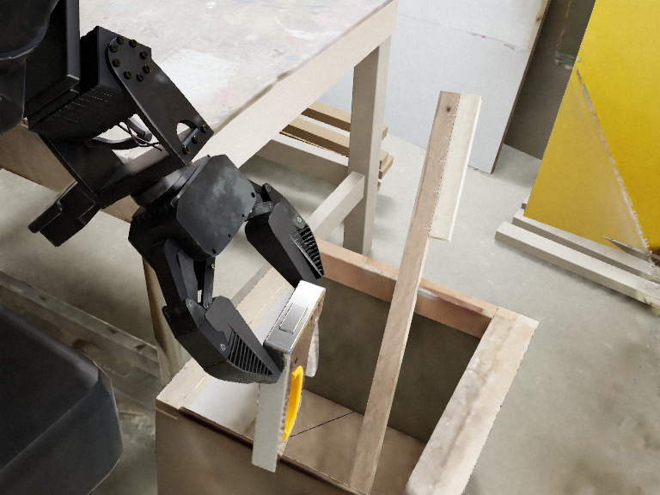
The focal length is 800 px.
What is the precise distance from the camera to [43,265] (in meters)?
1.398

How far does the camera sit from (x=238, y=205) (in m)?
0.580

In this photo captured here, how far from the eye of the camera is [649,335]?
1372mm

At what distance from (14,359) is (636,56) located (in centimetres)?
110.1

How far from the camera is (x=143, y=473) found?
110.3 centimetres

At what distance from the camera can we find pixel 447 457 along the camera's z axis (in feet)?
2.572

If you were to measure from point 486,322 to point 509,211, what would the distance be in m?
0.706

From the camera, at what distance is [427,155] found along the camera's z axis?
963 mm

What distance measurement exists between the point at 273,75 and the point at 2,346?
441 mm

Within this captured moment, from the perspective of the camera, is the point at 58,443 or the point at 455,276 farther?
the point at 455,276

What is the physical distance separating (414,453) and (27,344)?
0.546 m

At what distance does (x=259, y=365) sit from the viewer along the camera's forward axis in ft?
1.876

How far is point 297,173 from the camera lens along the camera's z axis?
65.12 inches

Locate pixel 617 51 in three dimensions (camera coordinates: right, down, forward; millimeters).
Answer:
(499, -339, 1387)

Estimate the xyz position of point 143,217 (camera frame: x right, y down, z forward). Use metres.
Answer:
(-0.129, -0.021, 0.555)

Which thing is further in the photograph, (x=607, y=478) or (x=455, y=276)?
(x=455, y=276)

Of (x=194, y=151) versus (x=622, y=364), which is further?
(x=622, y=364)
